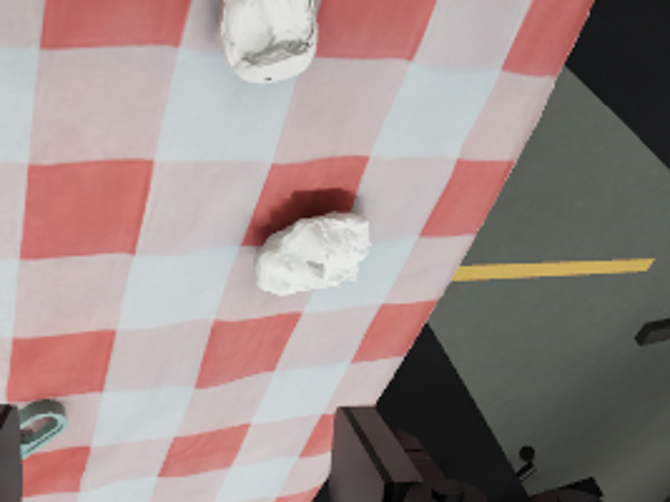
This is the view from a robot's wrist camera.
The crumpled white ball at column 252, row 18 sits 204 millimetres from the camera.
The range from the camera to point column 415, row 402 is 730 millimetres.
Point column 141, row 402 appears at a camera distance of 334 millimetres.
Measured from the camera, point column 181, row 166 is 251 millimetres away.
